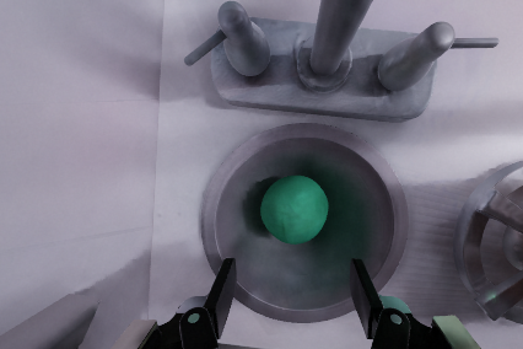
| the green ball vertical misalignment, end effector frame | Up: 2.3 cm. |
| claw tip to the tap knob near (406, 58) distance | 13.9 cm. |
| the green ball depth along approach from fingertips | 4.2 cm. |
